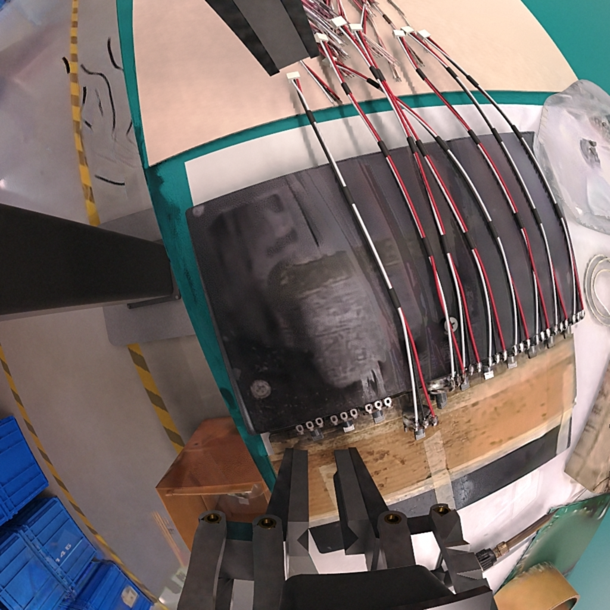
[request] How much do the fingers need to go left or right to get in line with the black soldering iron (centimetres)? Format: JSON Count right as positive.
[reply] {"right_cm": 14.0}
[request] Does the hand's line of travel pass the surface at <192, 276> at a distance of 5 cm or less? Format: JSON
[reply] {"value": false}
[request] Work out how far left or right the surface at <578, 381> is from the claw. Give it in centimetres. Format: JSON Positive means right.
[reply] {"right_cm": 20.4}
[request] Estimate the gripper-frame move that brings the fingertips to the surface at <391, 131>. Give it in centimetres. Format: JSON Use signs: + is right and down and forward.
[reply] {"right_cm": 4.3, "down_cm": -18.9, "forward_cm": 1.1}
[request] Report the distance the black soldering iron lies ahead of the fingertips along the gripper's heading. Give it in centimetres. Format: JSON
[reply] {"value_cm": 1.3}
